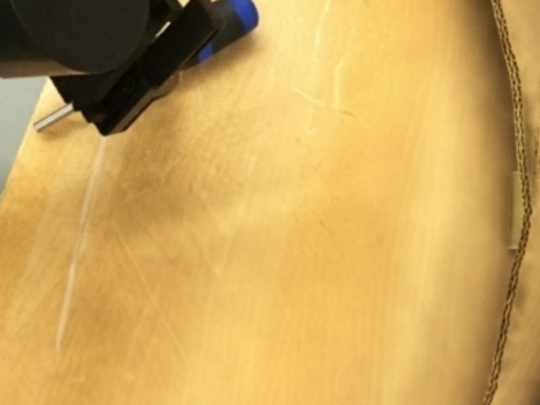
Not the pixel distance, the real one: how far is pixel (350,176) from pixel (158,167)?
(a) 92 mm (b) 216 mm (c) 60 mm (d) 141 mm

(d)

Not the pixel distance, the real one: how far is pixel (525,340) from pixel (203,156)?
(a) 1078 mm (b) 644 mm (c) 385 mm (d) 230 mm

(d)

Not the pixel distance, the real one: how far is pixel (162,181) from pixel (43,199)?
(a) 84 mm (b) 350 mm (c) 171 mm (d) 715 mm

(a)

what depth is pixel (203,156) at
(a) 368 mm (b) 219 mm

(a)

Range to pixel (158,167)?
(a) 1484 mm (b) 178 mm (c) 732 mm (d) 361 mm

(d)

